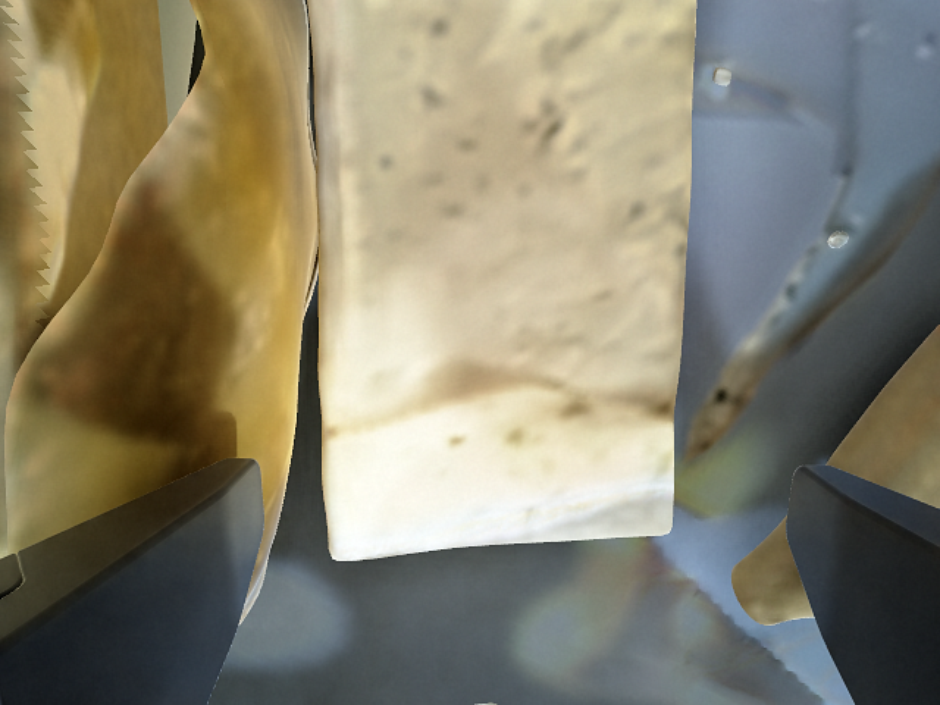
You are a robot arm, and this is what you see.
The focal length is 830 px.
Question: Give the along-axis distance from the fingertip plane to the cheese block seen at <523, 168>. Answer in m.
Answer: 0.019 meters

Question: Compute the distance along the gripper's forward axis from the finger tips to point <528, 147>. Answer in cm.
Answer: 1.9 centimeters

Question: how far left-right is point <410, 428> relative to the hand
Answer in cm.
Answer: left by 1.6 centimeters

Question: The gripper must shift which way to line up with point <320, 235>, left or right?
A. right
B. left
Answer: B. left

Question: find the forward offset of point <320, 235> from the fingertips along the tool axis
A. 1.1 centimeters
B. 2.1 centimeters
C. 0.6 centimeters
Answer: B. 2.1 centimeters

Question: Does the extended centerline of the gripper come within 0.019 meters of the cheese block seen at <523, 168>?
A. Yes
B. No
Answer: B. No

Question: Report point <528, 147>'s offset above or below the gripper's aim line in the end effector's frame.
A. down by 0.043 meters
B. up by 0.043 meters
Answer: B. up by 0.043 meters

